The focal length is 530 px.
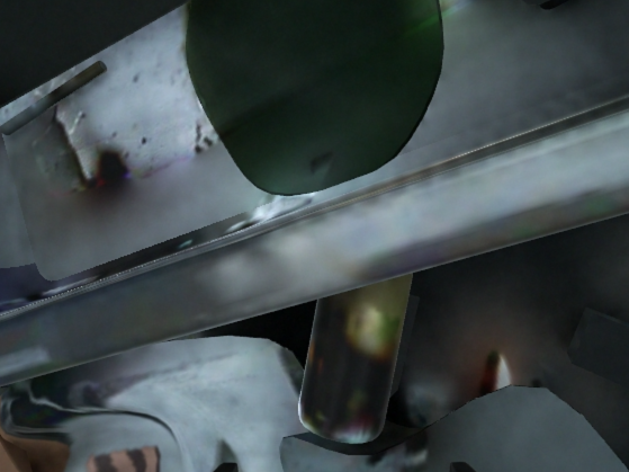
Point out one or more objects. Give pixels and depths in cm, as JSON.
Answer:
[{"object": "short dark cylinder", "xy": [364, 322], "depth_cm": 12.9}, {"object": "thin metal rod", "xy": [91, 74], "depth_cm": 24.5}]

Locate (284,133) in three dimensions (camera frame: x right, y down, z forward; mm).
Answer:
(-12, -40, 211)

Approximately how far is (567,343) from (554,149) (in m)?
0.13

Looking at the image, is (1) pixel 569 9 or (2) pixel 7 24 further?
(1) pixel 569 9

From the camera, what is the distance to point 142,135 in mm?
239

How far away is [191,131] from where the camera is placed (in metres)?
0.23

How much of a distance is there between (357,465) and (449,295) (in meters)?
0.07

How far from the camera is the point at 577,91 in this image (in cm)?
17.2

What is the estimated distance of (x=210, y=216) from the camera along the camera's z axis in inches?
8.82

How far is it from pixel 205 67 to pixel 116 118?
0.05 meters

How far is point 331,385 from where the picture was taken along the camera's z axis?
0.13 meters

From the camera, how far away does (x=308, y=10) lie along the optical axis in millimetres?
209

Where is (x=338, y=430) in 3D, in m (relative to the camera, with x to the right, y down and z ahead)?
(0.006, 0.048, 0.131)

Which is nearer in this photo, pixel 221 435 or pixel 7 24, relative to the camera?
pixel 7 24

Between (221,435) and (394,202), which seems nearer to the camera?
(394,202)

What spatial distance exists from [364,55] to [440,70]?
3.0 centimetres

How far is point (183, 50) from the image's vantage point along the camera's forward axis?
0.762 ft

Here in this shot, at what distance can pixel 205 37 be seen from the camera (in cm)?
22.7
